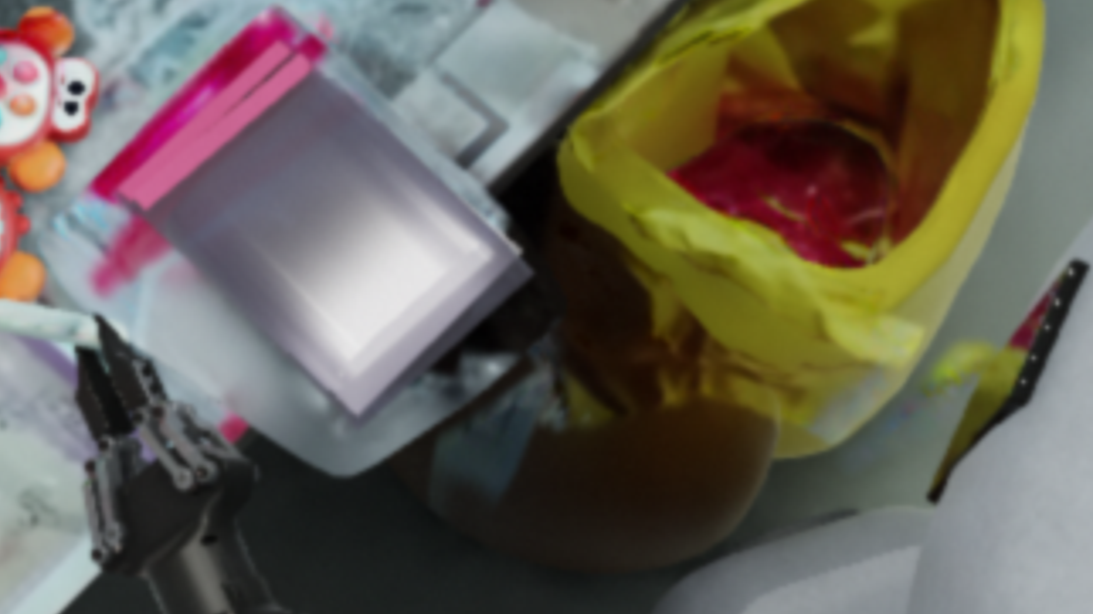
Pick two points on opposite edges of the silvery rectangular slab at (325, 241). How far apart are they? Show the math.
Physical span ~ 12.9 cm
Edge pixels: (249, 318), (413, 154)
Span in the image = sqrt((413 - 249)**2 + (318 - 154)**2) = 232 px
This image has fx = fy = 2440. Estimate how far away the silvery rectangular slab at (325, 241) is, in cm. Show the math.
Depth = focal length * physical span / span in the image = 2440 * 12.9 / 232 = 135.7 cm
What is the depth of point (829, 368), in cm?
180.0
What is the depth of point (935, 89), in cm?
202.5
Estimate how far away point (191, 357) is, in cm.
136.8
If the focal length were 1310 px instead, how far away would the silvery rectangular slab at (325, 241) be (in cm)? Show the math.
Depth = focal length * physical span / span in the image = 1310 * 12.9 / 232 = 72.8 cm
